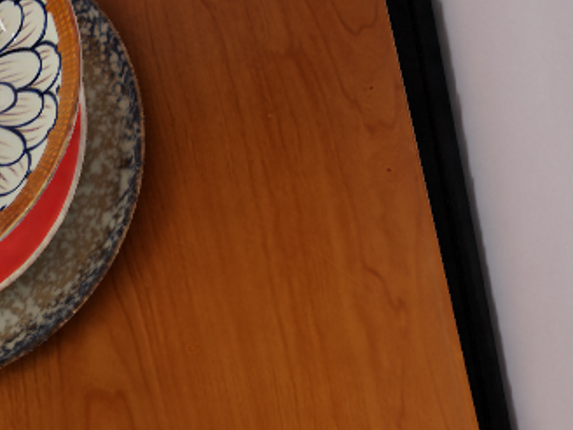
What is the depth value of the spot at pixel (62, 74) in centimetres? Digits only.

58.4

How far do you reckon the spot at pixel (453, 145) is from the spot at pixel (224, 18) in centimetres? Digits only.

15.6

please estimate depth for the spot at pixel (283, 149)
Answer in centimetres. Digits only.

73.5

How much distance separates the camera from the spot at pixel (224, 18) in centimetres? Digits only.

75.2

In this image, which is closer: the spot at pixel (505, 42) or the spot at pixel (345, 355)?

spot at pixel (505, 42)

